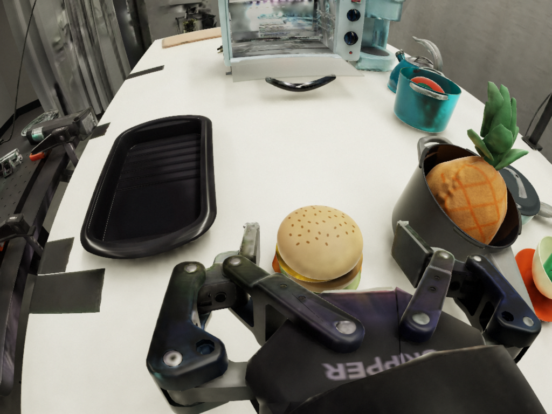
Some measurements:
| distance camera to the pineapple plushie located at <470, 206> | 7 inches |
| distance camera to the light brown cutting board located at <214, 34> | 35 inches |
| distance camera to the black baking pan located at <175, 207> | 12 inches |
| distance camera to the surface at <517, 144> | 16 inches |
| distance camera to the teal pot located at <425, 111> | 15 inches |
